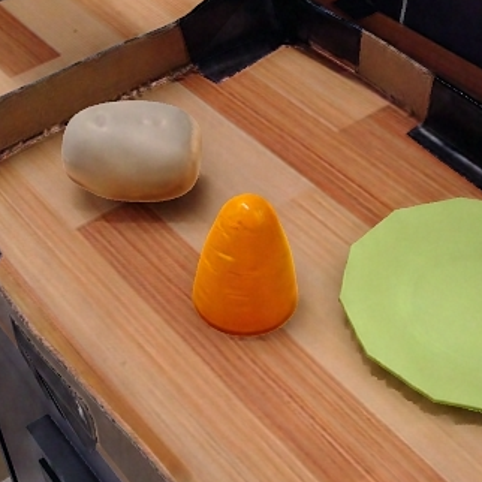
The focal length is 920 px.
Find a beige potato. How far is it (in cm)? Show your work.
Position in the image: (110, 141)
Edges: (61, 151), (202, 151)
Span in the image = 202 - 61 = 141 px
True span ≈ 5.4 cm
Depth = focal length × true span / span in the image = 920 × 5.4 / 141 = 35.2 cm
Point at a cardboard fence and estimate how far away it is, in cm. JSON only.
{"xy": [126, 72], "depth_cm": 41.2}
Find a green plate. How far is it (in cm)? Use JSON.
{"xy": [478, 337], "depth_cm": 30.7}
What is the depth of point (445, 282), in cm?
32.4
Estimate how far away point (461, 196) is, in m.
0.356
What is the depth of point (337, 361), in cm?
30.8
